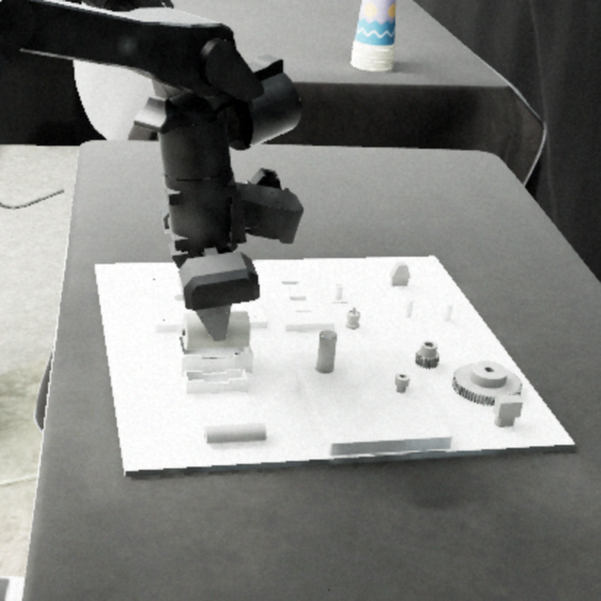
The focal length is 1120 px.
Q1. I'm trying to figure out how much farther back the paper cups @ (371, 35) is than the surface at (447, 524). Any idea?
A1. The paper cups @ (371, 35) is more remote from the camera than the surface at (447, 524) by 3.7 feet.

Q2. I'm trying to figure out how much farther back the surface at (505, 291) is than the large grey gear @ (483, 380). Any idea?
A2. The surface at (505, 291) is more remote from the camera than the large grey gear @ (483, 380) by 0.7 feet.

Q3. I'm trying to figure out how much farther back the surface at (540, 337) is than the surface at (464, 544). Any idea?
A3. The surface at (540, 337) is more remote from the camera than the surface at (464, 544) by 1.0 feet.

